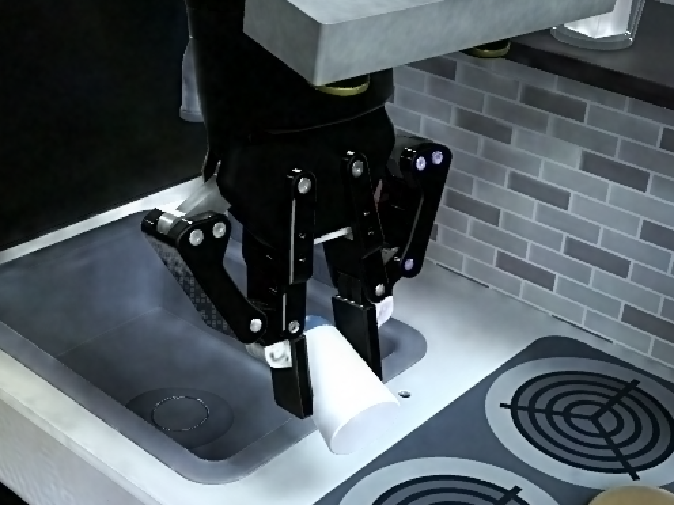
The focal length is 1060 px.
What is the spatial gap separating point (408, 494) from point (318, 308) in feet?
0.598

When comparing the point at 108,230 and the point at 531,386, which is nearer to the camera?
the point at 531,386

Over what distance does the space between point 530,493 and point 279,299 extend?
18.6 centimetres

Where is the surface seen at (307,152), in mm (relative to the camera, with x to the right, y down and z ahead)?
(-11, -38, 405)

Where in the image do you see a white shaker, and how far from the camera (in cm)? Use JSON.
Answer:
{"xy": [366, 402], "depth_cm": 42.5}

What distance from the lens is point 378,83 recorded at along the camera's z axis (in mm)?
385

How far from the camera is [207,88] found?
1.265 feet

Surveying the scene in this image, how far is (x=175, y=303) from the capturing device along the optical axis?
0.760m

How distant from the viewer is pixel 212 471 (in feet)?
1.694

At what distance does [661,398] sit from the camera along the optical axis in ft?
1.946

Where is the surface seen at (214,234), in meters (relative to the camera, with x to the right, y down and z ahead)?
(-0.045, -0.007, 0.385)

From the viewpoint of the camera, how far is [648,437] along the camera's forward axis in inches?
22.08

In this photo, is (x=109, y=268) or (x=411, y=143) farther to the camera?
(x=109, y=268)

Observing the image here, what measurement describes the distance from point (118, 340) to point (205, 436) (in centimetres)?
12.5

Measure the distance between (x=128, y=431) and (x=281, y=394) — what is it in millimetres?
131

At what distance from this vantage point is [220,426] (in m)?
0.656

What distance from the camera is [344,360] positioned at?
0.440 m

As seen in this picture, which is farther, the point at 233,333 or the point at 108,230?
the point at 108,230
